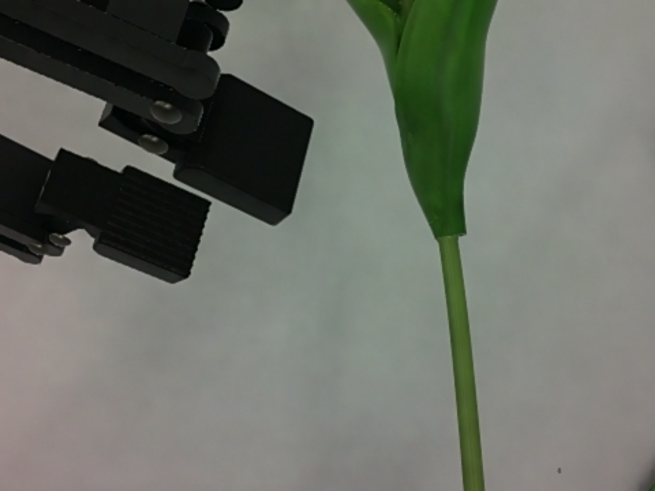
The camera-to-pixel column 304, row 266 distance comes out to three hundred forty-five millimetres.
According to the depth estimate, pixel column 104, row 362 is three hundred thirty-four millimetres from the camera.
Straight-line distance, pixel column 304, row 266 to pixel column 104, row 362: ninety-one millimetres.
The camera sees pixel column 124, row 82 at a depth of one hundred eleven millimetres.
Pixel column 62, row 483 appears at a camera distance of three hundred sixteen millimetres.
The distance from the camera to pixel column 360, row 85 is three hundred seventy-nine millimetres.
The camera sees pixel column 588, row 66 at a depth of three hundred seventy-five millimetres.
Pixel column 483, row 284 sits three hundred thirty-seven millimetres from the camera.
